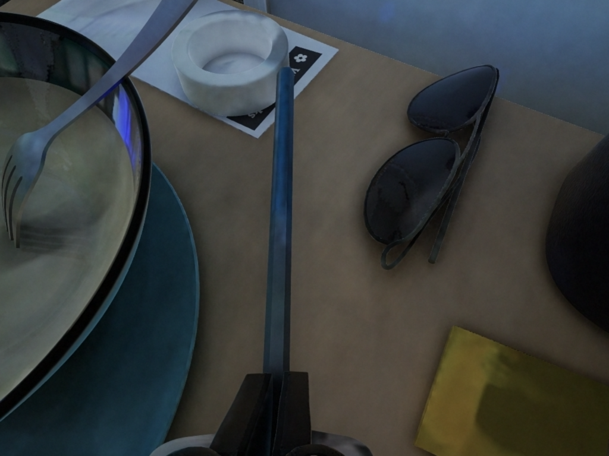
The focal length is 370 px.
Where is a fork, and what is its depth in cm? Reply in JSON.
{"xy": [162, 22], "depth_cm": 14.1}
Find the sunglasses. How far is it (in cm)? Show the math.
Position in the image: (398, 180)
Edge pixels: (397, 152), (465, 177)
Size in pixels = √((465 − 397)² + (177 − 152)²) = 72 px
Real size ≈ 4.0 cm
Depth = focal length × real size / size in pixels = 370 × 4.0 / 72 = 20.6 cm
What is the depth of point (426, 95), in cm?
23.6
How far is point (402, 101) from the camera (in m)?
0.246
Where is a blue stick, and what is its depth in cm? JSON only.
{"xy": [285, 108], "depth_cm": 15.1}
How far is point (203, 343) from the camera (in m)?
0.175
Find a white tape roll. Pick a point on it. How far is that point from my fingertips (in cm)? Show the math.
Where the fingertips would meet: pixel (275, 408), depth ≈ 10.3 cm
White tape roll: pixel (223, 94), depth ≈ 22.2 cm
Forward = object depth − fingertip depth = 22.2 − 10.3 = 11.9 cm
Right of the fingertips ≈ -4.0 cm
Down from the fingertips ≈ -12.9 cm
Straight-line distance = √(forward² + right² + down²) = √(11.9² + (-4.0)² + (-12.9)²) = 18.0 cm
